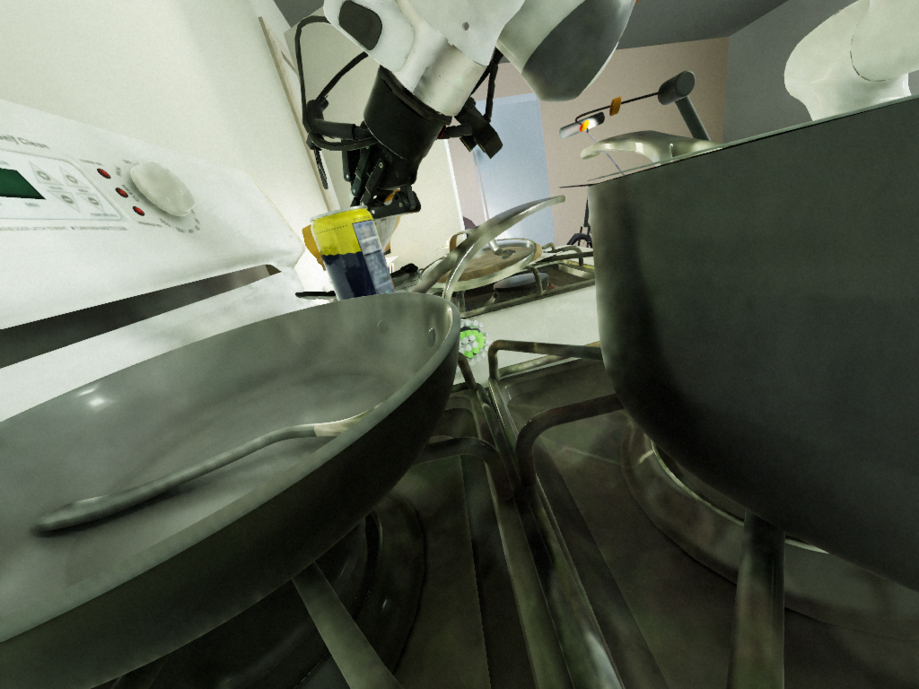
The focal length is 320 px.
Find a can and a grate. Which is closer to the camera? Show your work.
Can: pixel (351, 239), depth ≈ 28.1 cm
Grate: pixel (564, 632), depth ≈ 9.2 cm
Compare the depths: 9.2 < 28.1
Answer: grate
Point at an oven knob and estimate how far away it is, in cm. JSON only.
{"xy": [178, 203], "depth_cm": 32.5}
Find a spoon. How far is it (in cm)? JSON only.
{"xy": [94, 505], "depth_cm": 12.6}
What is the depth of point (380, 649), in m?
0.120
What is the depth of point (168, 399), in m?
0.190
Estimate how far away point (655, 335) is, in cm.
7.5
